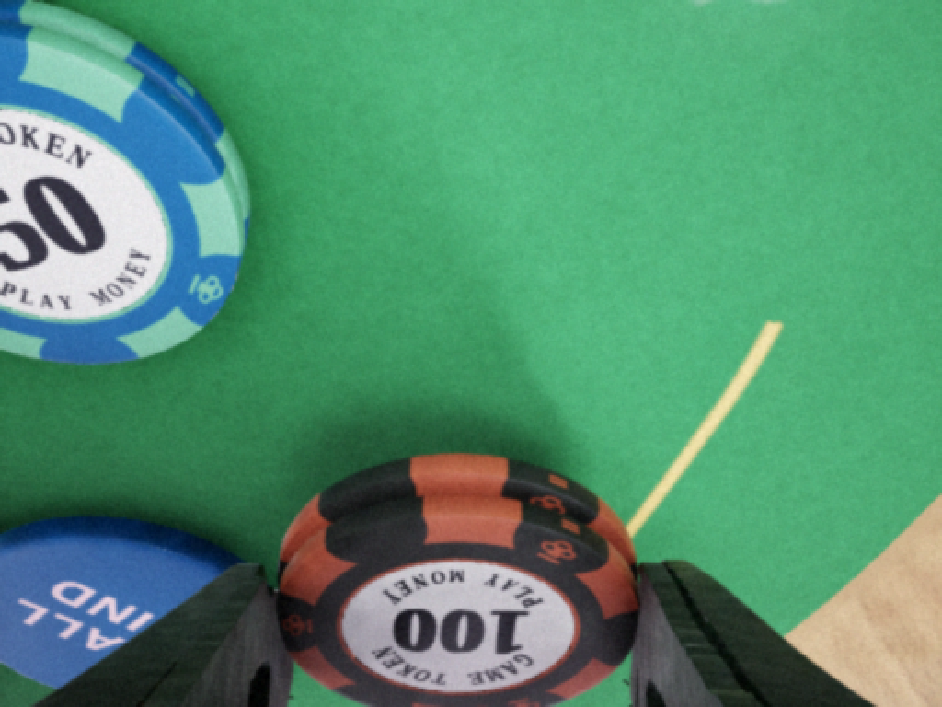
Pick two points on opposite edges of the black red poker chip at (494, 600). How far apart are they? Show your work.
Physical size ≈ 3.8 cm
Endpoints: (275, 600), (639, 600)
Size in pixels = 639 - 275 = 364 px
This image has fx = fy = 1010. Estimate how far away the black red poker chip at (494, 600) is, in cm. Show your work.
Depth = focal length * physical size / size in pixels = 1010 * 3.8 / 364 = 10.5 cm
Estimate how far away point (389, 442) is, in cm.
13.1
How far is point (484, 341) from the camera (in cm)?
11.8
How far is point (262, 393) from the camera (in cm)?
12.4
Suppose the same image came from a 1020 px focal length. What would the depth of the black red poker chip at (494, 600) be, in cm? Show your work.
Depth = focal length * physical size / size in pixels = 1020 * 3.8 / 364 = 10.6 cm
